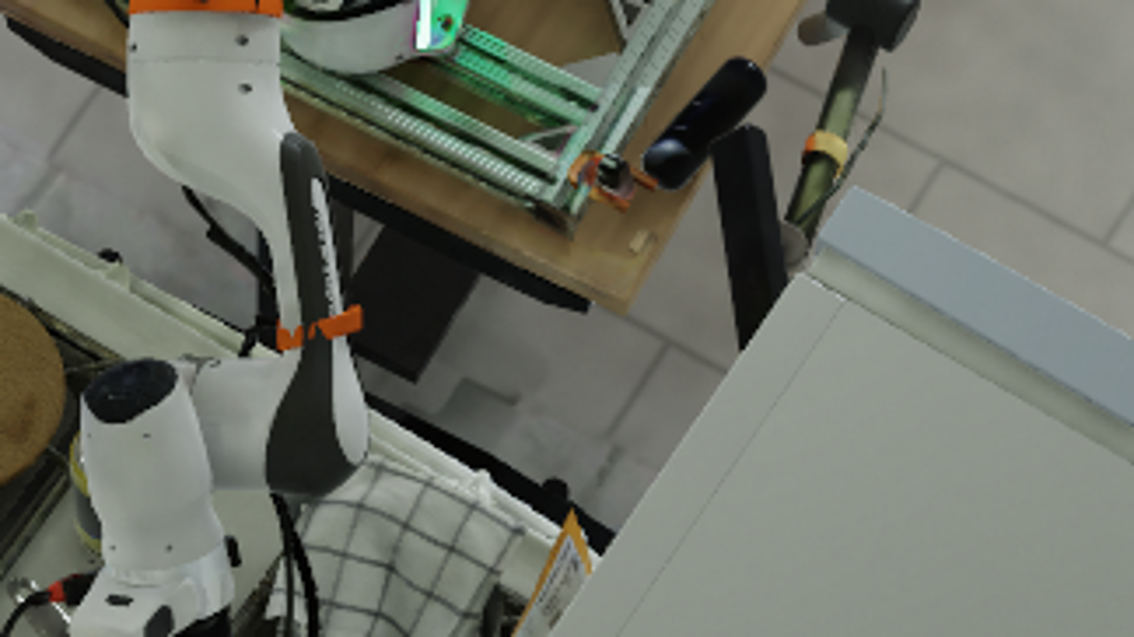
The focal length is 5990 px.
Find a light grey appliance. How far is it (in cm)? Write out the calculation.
Position in the image: (1020, 320)
Edge pixels: (965, 366), (1019, 273)
Apparent size = sqrt((1019 - 965)^2 + (366 - 273)^2) = 108 px
Actual size: about 7.7 cm
Distance = focal length * actual size / apparent size = 5990 * 7.7 / 108 = 427.1 cm
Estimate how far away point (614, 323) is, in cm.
573.5
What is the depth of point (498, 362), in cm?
572.0
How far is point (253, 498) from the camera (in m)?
4.68
